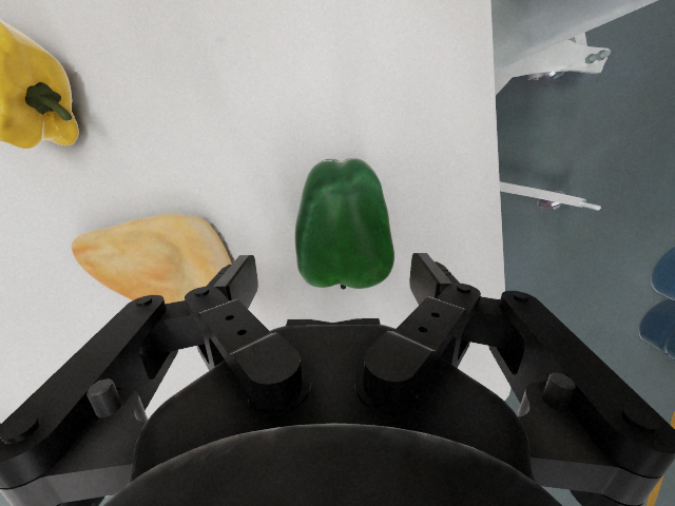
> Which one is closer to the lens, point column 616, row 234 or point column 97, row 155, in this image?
Point column 97, row 155
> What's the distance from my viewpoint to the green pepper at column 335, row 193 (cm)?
17.2 cm
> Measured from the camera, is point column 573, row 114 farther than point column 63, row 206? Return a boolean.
True
